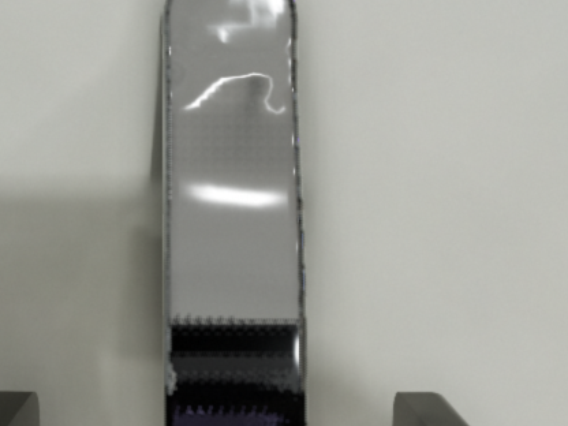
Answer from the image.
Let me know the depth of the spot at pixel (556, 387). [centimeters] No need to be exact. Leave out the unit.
18
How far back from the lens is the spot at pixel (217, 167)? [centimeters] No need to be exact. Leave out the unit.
15
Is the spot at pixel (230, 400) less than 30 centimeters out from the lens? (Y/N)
Y
